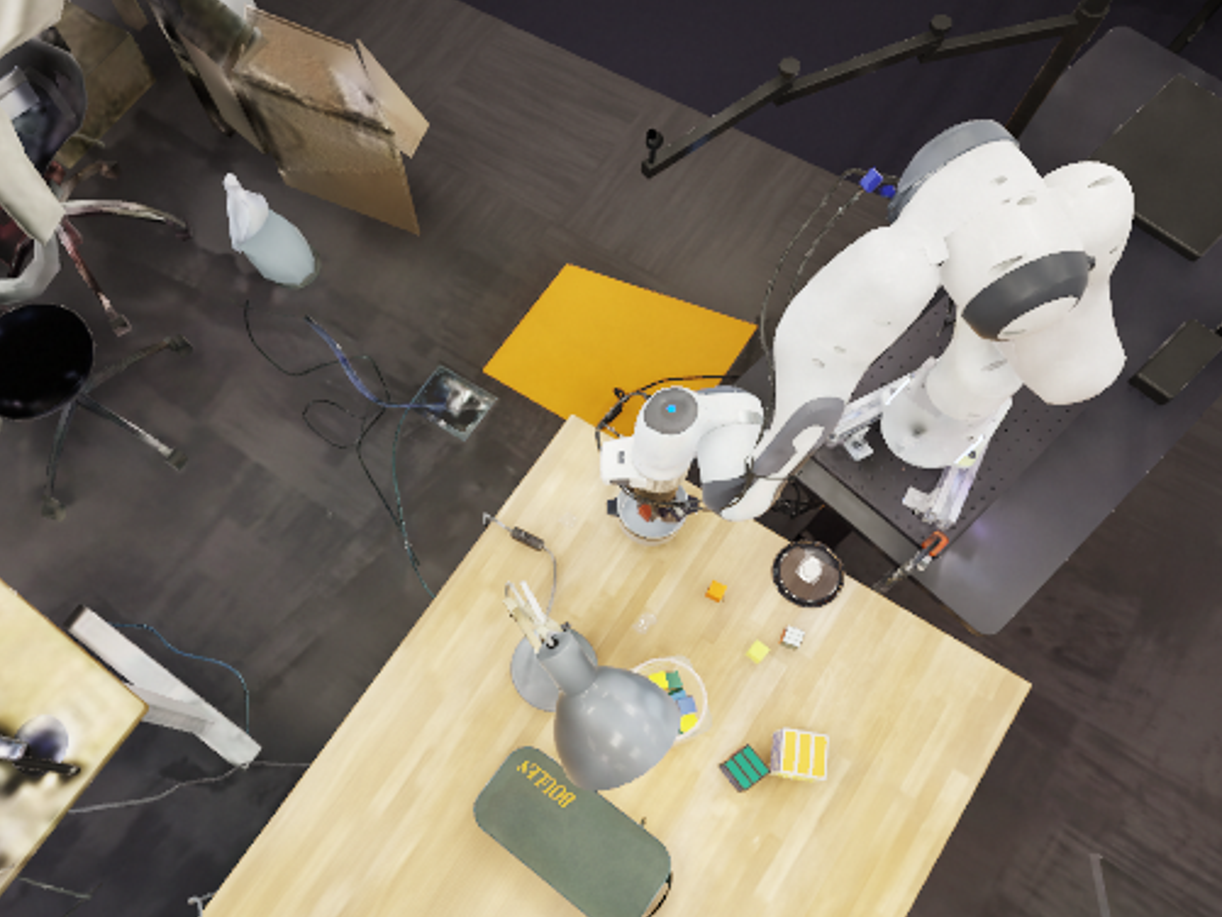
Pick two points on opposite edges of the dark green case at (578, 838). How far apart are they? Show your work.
Actual size ~ 15.5 cm
Opposite edges: (544, 880), (609, 801)
Size in pixels = sqrt((609 - 544)**2 + (880 - 801)**2) = 102 px
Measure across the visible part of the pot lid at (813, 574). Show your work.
Actual size ~ 12.2 cm
Opposite edges: (770, 574), (843, 574)
Size in pixels = 843 - 770 = 73 px
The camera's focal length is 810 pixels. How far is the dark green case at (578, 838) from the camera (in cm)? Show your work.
Depth = focal length * actual size / size in pixels = 810 * 15.5 / 102 = 123.1 cm
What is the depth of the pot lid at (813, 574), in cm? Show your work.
Depth = focal length * actual size / size in pixels = 810 * 12.2 / 73 = 135.4 cm
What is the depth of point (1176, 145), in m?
1.526
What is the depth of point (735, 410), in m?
1.078
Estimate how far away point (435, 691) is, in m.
1.410
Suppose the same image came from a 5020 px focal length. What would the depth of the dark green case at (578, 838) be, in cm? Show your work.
Depth = focal length * actual size / size in pixels = 5020 * 15.5 / 102 = 762.8 cm
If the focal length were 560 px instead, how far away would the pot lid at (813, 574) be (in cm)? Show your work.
Depth = focal length * actual size / size in pixels = 560 * 12.2 / 73 = 93.6 cm
